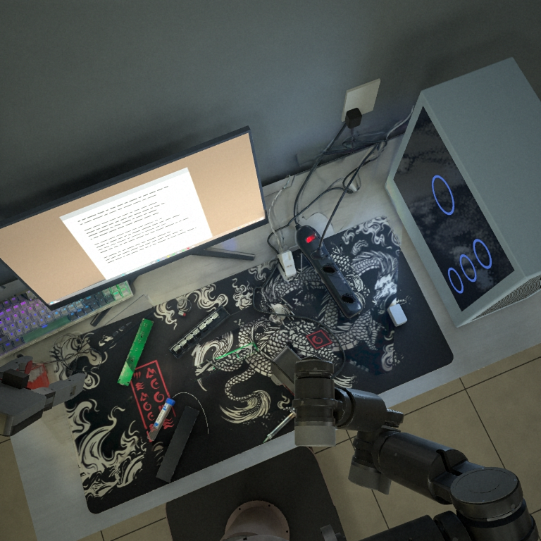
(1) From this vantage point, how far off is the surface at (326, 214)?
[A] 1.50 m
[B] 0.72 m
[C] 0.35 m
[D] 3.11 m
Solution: A
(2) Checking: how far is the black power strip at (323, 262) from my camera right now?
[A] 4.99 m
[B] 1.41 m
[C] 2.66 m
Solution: B
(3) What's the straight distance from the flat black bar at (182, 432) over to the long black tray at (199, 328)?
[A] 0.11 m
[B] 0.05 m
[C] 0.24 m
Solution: C
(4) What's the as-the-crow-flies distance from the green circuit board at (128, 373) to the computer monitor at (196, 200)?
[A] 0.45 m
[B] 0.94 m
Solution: A
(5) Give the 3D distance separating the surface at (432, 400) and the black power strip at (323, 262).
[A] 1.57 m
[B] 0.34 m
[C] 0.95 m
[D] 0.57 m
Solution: C
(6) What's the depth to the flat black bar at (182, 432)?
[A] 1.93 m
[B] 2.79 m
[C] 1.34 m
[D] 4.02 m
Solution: C
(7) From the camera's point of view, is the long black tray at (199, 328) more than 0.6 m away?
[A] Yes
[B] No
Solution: A
